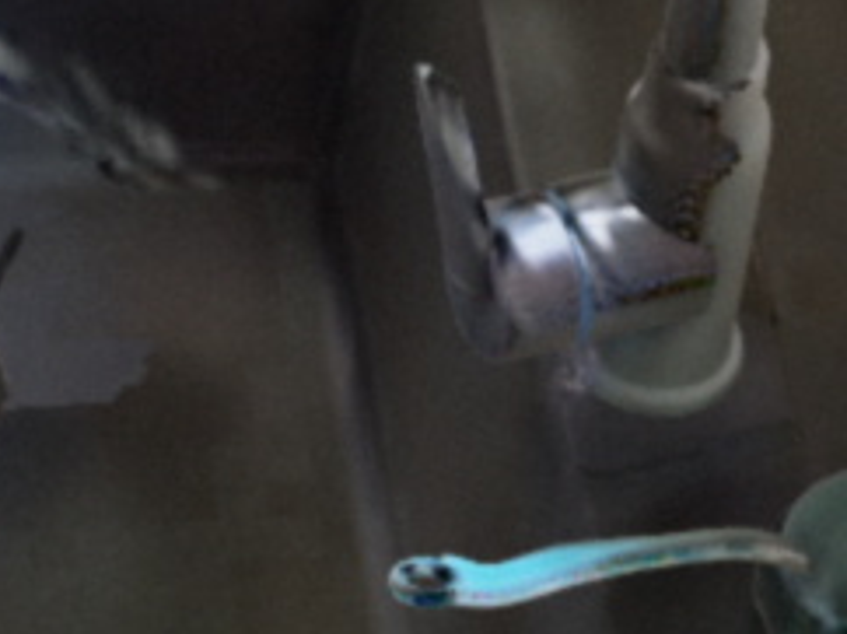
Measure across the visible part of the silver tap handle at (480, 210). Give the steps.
Actual size ~ 3.2 cm
Endpoints: (437, 219), (545, 197)
Size in pixels = sqrt((545 - 437)**2 + (219 - 197)**2) = 110 px
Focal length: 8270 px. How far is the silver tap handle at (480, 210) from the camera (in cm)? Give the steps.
Distance from the camera = focal length * actual size / size in pixels = 8270 * 3.2 / 110 = 240.6 cm
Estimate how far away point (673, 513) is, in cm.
242.2
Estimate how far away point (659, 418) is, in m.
2.445
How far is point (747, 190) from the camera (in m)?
2.382
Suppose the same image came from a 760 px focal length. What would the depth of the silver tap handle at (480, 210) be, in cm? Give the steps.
Distance from the camera = focal length * actual size / size in pixels = 760 * 3.2 / 110 = 22.1 cm
